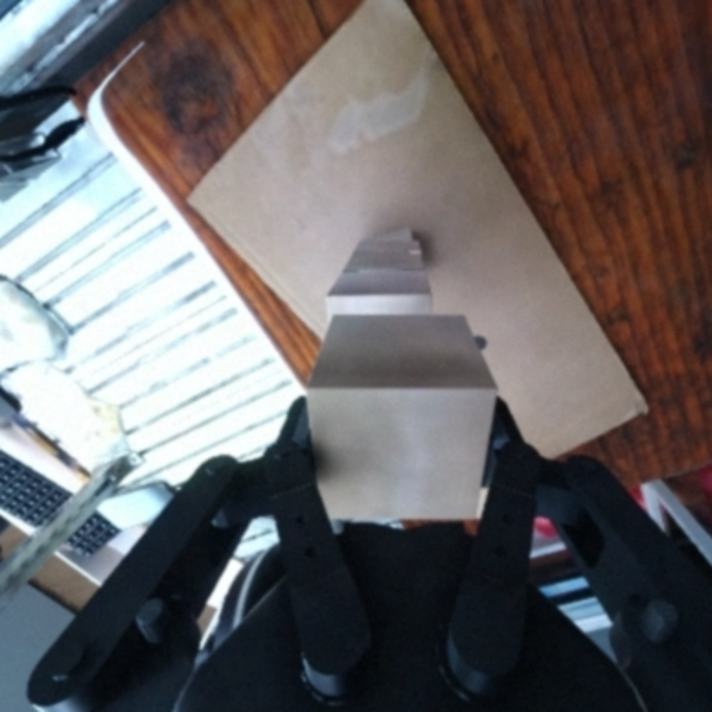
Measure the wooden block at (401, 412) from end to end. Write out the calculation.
True size ≈ 8.1 cm
Opposite edges: (401, 315), (401, 518)
Size in pixels = 518 - 315 = 203 px
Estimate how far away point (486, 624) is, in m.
0.065
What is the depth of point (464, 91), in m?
0.359
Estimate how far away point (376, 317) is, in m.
0.158
